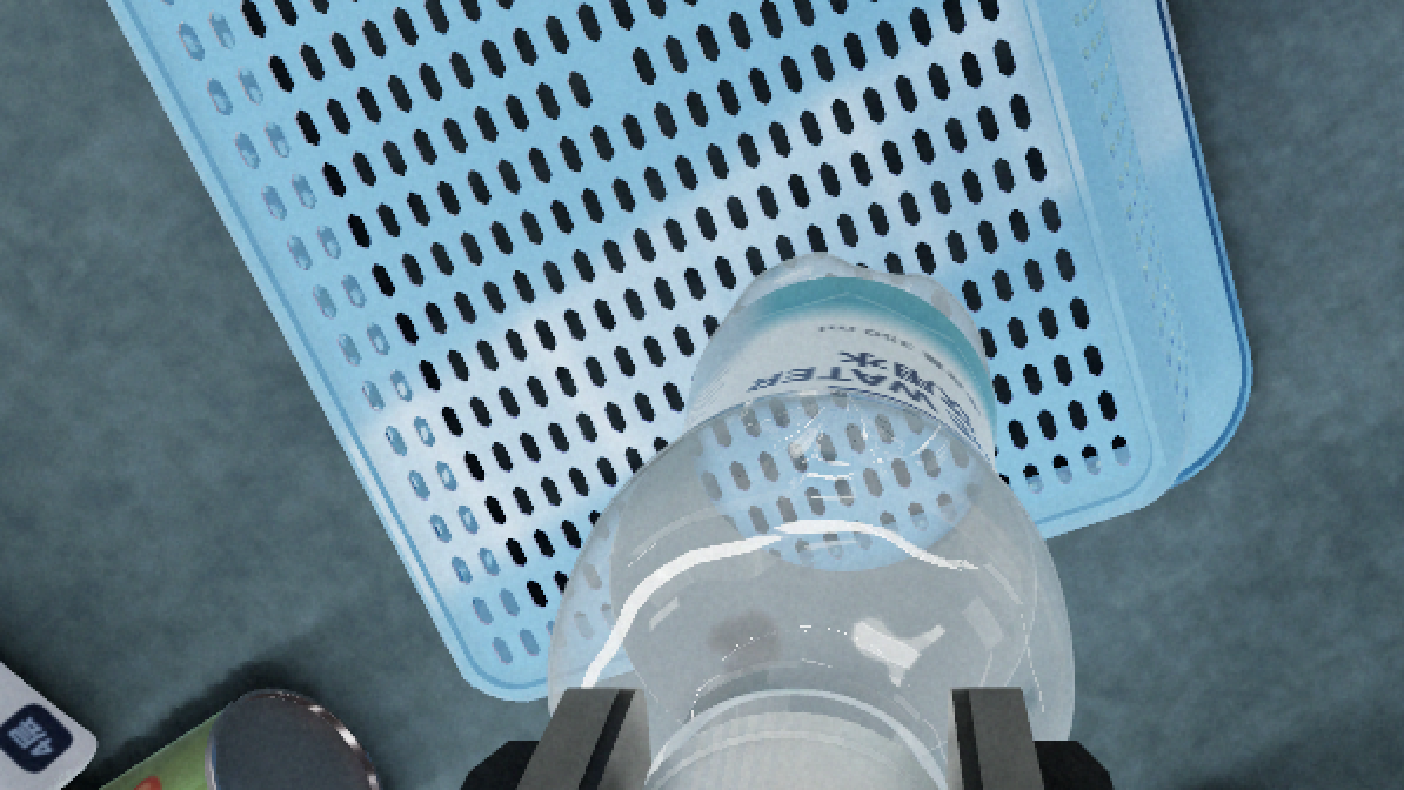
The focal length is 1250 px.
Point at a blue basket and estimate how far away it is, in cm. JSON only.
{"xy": [1172, 431], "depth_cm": 29.9}
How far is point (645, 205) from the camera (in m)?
0.277
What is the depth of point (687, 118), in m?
0.271
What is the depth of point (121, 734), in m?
0.440
